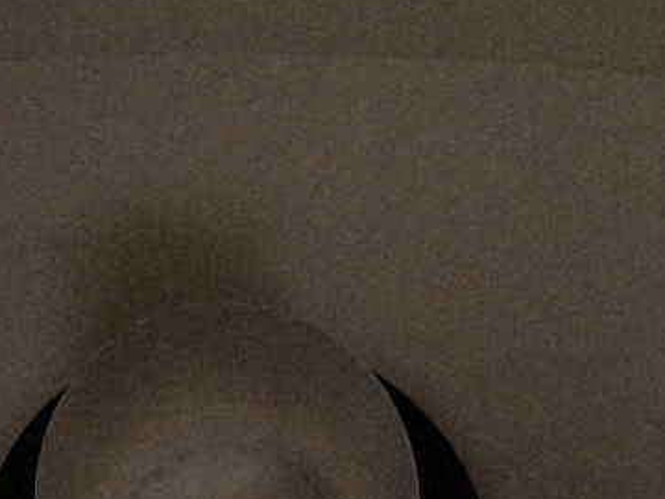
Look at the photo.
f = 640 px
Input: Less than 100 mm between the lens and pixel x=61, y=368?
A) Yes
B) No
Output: B
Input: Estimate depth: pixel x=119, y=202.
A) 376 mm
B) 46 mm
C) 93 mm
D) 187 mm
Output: D
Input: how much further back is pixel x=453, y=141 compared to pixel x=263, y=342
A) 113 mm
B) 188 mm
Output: A
